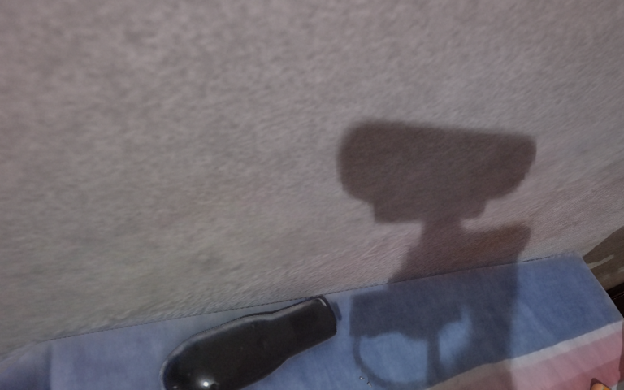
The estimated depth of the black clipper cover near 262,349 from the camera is 33.0 cm.
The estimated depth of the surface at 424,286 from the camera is 45.3 cm.
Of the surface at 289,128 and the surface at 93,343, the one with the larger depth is the surface at 93,343.
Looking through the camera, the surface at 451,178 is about 28.2 cm away.
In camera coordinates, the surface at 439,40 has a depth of 17.3 cm.
